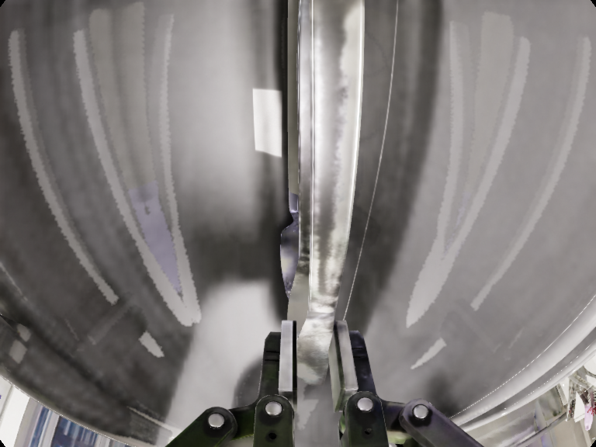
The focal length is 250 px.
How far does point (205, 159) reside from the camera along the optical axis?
0.089 m

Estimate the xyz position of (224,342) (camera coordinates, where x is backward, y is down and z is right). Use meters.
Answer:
(-0.138, 0.072, -0.044)

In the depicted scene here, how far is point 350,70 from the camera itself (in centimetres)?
4.1

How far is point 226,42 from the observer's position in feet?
0.232

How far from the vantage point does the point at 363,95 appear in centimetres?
8.5

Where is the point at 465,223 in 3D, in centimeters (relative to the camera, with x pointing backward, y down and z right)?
(-6.8, 0.0, 5.3)

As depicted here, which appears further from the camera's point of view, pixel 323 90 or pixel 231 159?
pixel 231 159

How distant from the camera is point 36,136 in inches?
1.07

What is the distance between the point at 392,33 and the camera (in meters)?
0.068

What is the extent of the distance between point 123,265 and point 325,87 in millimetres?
67

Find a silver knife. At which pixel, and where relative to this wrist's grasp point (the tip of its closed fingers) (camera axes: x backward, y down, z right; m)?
(337, 125), offset (0.062, -0.072, 0.001)

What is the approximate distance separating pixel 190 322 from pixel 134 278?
0.045 metres

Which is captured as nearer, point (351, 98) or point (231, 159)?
point (351, 98)

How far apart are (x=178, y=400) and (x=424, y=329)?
0.355 feet

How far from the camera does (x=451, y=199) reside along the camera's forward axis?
7.4cm

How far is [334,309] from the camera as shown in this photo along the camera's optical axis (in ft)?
0.284
